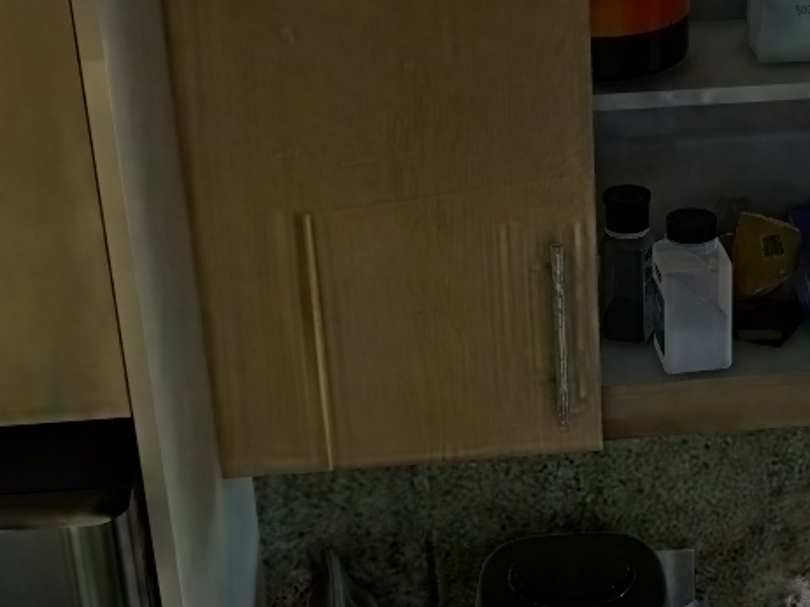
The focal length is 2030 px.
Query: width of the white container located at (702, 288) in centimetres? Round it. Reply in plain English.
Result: Roughly 9 cm.
